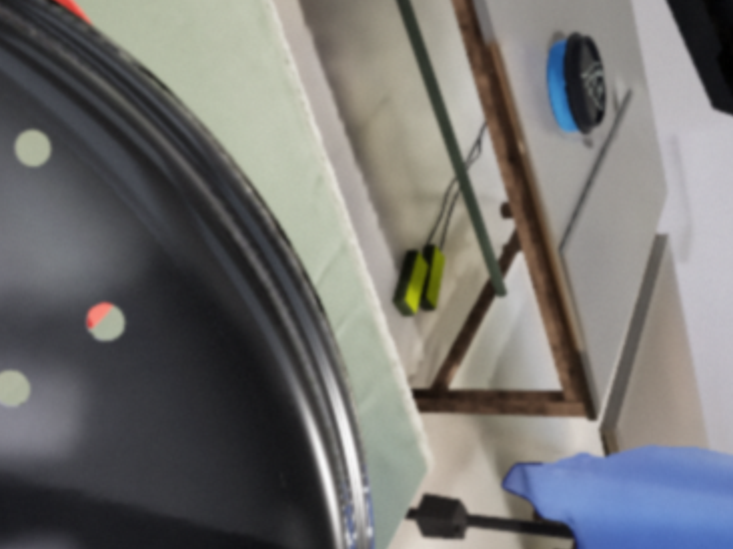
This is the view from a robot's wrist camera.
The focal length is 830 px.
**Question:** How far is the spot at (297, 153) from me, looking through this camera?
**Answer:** 76.8 centimetres.

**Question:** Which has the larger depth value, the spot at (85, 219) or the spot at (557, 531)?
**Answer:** The spot at (557, 531).

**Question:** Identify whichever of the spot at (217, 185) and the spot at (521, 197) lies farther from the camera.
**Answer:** The spot at (521, 197).

